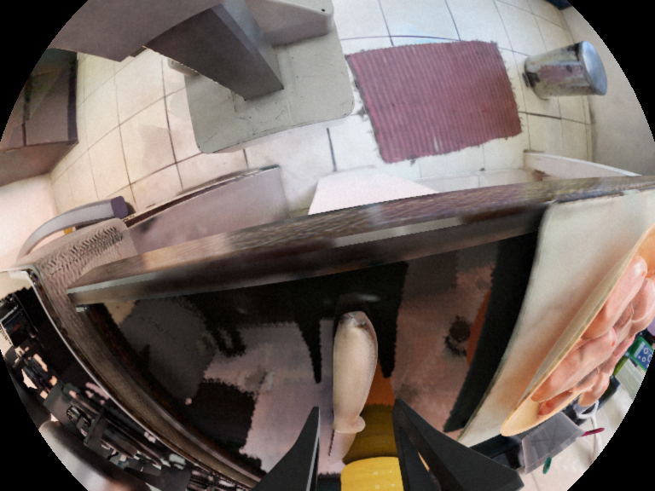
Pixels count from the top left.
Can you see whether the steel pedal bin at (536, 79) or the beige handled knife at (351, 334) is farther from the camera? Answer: The steel pedal bin.
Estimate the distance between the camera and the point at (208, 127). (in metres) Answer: About 0.598 meters.
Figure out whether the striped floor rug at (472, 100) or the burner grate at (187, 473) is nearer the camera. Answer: The burner grate.
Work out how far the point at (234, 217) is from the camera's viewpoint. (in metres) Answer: About 0.423 meters.
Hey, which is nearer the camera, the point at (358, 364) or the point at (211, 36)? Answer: The point at (358, 364).
